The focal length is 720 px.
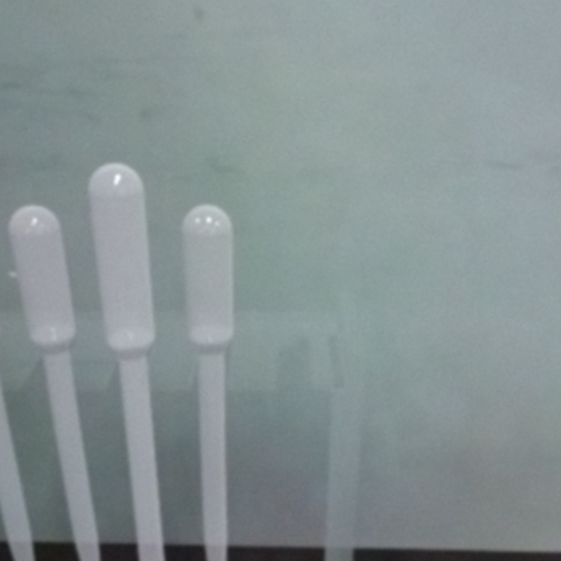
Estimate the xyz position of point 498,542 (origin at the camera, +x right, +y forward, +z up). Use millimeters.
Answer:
(238, 764, -286)

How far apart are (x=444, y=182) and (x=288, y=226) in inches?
5.29

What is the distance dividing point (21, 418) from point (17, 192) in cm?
23.0

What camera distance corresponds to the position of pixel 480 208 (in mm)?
624

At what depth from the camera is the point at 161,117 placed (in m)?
0.596

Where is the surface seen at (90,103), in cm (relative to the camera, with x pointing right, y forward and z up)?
(-15.1, 59.2, 13.8)

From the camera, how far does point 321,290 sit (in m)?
0.652

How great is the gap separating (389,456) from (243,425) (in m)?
0.153

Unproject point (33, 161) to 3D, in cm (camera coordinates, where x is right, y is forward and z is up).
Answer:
(-20.4, 60.9, 9.5)

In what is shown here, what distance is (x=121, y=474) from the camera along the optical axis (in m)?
0.731

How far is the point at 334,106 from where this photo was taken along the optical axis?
59.3 centimetres

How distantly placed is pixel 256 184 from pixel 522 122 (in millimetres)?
218

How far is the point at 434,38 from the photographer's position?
57.4cm

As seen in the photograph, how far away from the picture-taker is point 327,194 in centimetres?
61.9

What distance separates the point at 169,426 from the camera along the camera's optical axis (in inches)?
27.88

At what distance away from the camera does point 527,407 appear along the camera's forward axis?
2.291 feet
